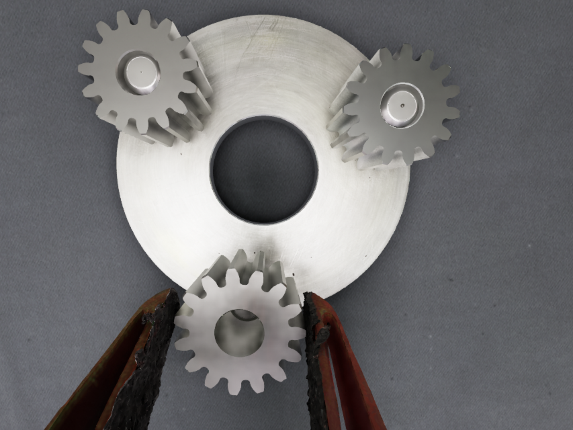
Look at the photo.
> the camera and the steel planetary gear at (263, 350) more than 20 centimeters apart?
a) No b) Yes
a
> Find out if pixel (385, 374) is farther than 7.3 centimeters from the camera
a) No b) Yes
b
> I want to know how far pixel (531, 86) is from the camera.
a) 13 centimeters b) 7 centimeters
a
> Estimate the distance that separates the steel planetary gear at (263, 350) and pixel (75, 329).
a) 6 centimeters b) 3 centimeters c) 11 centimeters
c
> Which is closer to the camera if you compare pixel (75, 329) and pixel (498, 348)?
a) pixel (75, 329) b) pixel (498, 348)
a
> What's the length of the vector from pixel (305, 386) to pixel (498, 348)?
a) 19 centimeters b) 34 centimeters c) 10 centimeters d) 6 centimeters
c
